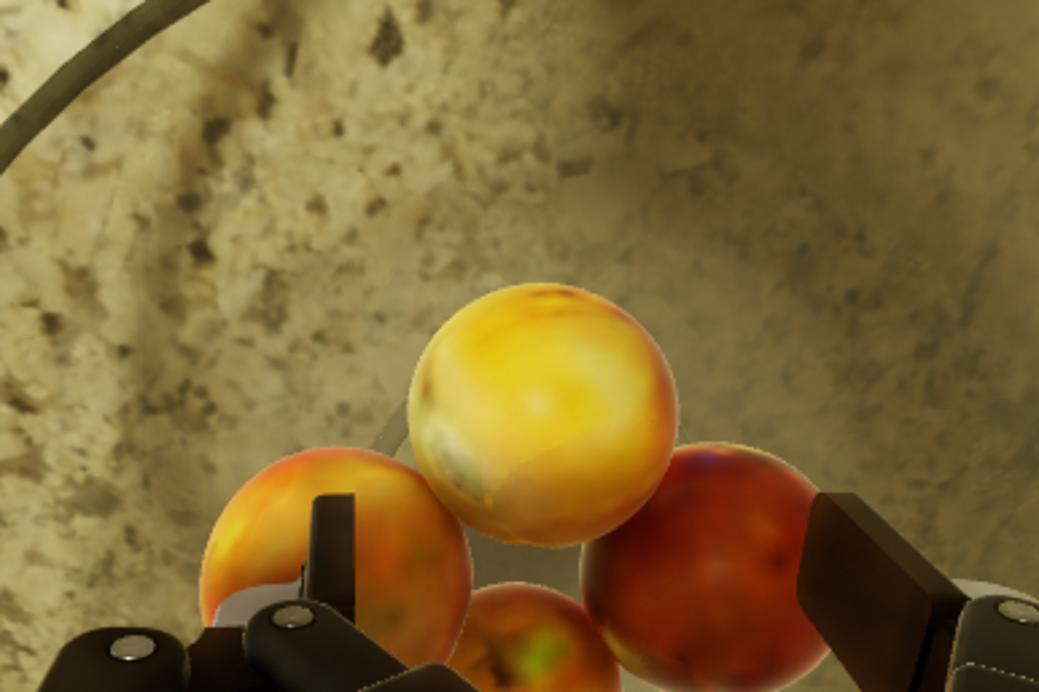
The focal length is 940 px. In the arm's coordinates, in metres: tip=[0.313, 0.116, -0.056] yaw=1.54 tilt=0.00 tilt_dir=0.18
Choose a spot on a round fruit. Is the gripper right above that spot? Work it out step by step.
Round fruit: at (558, 375)
Where the gripper would land: (549, 471)
Offset right in the image ≈ 0.000 m
Offset up in the image ≈ 0.018 m
Image right, in the arm's axes = (cos(yaw), sin(yaw)) = (cos(1.54), sin(1.54)) = (0.031, 1.000)
Image up, in the arm's axes = (-sin(yaw), cos(yaw)) = (-1.000, 0.031)
Move = offset right · image right + offset up · image up = 0.000 · (0.031, 1.000) + 0.018 · (-1.000, 0.031) = (-0.018, 0.001) m
Goal = tip + move = (0.313, 0.116) + (-0.018, 0.001) = (0.295, 0.117) m
Length of the move = √((-0.018)² + 0.001²) = 0.018 m
Lined up (within 0.02 m)? 0.018 < 0.02, so yes
